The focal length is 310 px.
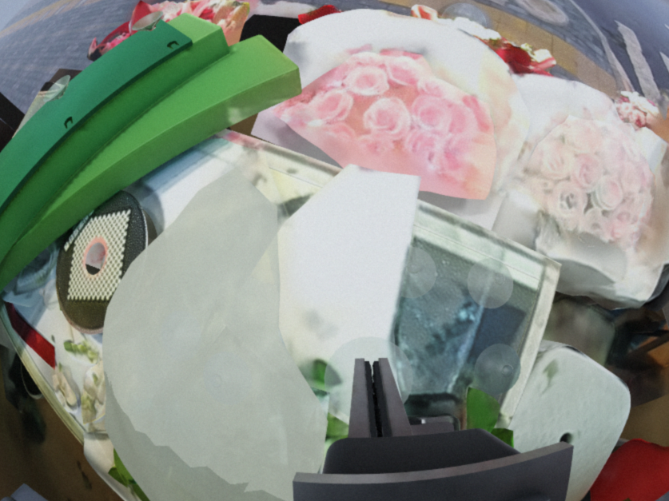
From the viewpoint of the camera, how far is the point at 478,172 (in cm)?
38.3

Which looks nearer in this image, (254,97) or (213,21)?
(254,97)

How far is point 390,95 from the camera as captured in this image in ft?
1.413

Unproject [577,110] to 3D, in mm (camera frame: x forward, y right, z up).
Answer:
(410, 445, 255)

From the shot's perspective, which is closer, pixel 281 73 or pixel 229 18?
pixel 281 73

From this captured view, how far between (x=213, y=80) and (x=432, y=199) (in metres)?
0.329

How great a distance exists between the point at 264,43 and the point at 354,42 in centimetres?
24.4

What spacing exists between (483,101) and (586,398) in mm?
516

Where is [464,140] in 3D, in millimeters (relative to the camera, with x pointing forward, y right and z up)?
(408, 189, 160)

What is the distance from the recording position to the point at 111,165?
24.8cm

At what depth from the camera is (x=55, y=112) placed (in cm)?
22.4

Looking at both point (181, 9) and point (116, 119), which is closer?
point (116, 119)

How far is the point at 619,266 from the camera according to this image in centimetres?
34.4

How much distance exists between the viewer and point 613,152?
348mm

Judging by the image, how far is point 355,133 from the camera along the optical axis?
16.58 inches

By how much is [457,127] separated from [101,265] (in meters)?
0.499

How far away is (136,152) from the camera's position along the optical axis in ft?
0.834
